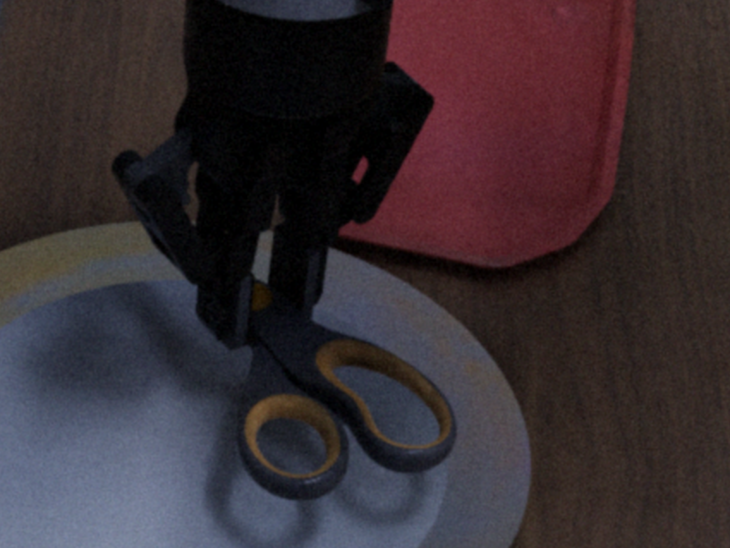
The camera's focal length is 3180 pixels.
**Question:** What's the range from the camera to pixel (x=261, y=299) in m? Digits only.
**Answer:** 1.24

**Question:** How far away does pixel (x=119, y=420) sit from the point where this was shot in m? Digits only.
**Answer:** 1.25

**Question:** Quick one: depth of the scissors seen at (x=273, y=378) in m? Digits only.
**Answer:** 1.21

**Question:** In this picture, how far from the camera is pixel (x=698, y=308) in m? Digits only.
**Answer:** 1.34

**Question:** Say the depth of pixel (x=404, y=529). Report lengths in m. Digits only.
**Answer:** 1.21

